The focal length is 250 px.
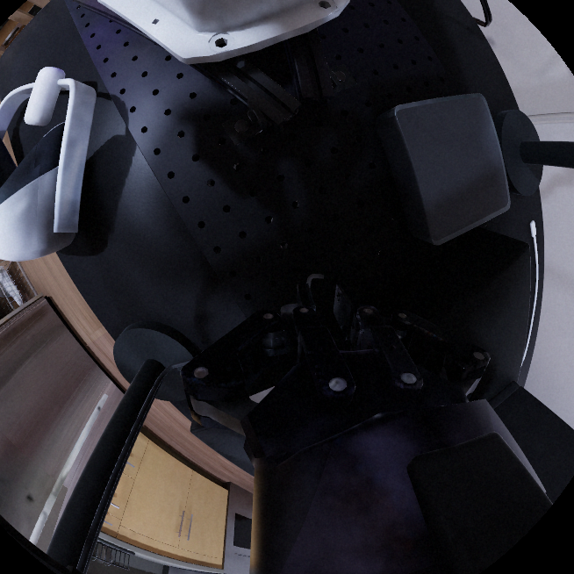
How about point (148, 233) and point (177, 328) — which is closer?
point (148, 233)

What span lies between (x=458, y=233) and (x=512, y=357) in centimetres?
17.2

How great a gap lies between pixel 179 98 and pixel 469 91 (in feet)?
1.01

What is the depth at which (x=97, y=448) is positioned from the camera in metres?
0.13

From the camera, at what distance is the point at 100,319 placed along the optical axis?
23.4 cm

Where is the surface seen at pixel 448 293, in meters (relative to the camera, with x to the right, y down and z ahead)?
(0.132, 0.007, 0.176)

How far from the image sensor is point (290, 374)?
90 millimetres

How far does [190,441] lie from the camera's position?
4.709 feet

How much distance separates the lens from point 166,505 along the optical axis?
1036 millimetres

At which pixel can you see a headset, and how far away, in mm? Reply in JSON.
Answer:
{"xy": [37, 200], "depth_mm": 114}

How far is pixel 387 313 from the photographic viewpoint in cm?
20.1

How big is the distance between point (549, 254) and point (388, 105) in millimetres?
1250

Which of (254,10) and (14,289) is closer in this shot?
(254,10)

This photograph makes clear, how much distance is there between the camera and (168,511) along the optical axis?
101.6cm

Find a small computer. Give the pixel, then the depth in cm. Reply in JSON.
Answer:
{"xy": [443, 168], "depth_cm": 15.8}

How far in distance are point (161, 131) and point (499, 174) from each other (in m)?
0.31

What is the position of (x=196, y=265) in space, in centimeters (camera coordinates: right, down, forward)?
(-8.4, -2.0, 22.3)

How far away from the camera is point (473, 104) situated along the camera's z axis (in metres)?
0.14

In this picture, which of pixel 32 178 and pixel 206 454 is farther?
pixel 206 454
